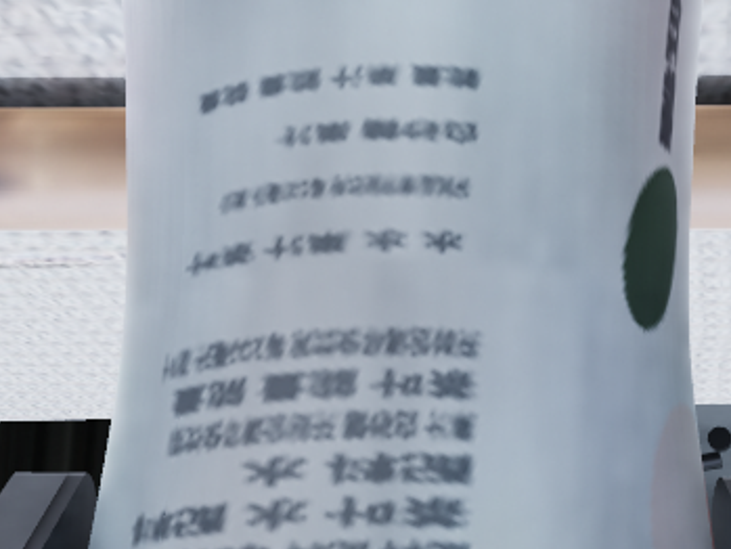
Estimate depth: the point at (202, 57). Tell me briefly.
It's roughly 137 millimeters from the lens.
Estimate how far from the lens the point at (665, 348) is. Tell me briefly.
Somewhere near 133 millimeters.
Find the depth of the point at (545, 158). Tell me briefly.
129 millimeters or so.
Quick one: the point at (292, 22) or the point at (717, 394), which is farther out from the camera? Tell me briefly.
The point at (717, 394) is the more distant one.
What distance is the point at (357, 95) from the camera at? Tell me briefly.
Close to 129 millimeters.
Find the distance between the point at (336, 413) and the camera. Tell me briefly.
The depth is 120 millimeters.
What's the spatial distance between the point at (292, 22) and the point at (665, 348)? Tell me briefly.
Roughly 42 millimeters in a straight line.
Determine the distance from the point at (545, 158) to the point at (717, 394). Tell me briefly.
It's about 407 millimeters.
